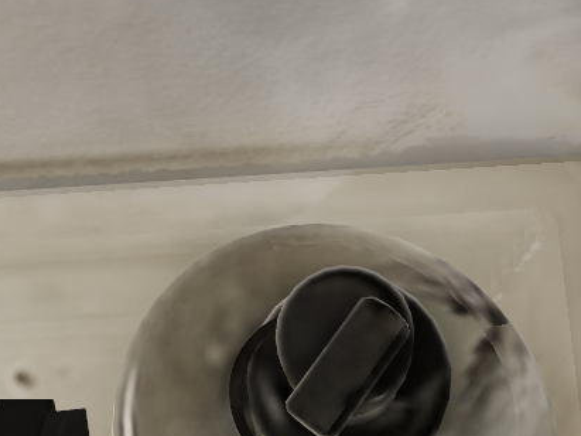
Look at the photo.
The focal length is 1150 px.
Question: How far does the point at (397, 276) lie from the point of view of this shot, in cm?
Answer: 17.8

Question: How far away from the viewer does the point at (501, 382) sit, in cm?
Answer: 17.2

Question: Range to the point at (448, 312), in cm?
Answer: 17.5

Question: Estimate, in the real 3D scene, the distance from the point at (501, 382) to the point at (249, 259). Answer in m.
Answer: 0.044

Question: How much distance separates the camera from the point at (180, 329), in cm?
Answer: 17.9

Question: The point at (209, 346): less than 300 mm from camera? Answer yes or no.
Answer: yes

